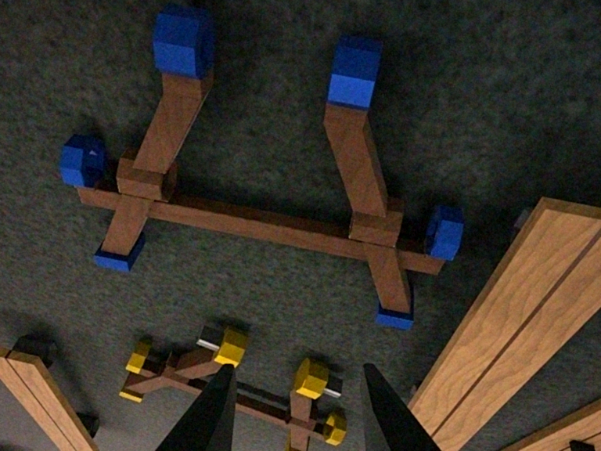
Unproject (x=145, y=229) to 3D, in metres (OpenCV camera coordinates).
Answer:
(-0.061, 0.001, 0.182)

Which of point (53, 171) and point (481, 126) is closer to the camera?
point (481, 126)

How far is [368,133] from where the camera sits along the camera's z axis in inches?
4.95

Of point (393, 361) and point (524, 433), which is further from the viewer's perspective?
point (524, 433)

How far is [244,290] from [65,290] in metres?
0.095

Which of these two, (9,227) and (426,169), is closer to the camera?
(426,169)

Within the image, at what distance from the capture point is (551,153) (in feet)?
0.423

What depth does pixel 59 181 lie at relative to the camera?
17.1 cm

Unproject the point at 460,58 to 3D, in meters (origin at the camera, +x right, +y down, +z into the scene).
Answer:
(0.040, -0.041, 0.115)

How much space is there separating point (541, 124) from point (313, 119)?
6.2 cm

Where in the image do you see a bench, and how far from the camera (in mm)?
(66, 431), 319 mm

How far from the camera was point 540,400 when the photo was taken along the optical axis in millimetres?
220

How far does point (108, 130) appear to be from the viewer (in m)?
0.150

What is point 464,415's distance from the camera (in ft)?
0.637

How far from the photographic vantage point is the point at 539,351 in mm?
155

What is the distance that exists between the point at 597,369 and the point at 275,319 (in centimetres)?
13.9

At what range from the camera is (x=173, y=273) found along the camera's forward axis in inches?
7.86

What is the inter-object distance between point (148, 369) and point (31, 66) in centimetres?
16.8

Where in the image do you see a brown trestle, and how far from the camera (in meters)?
[182,53], 0.109 meters
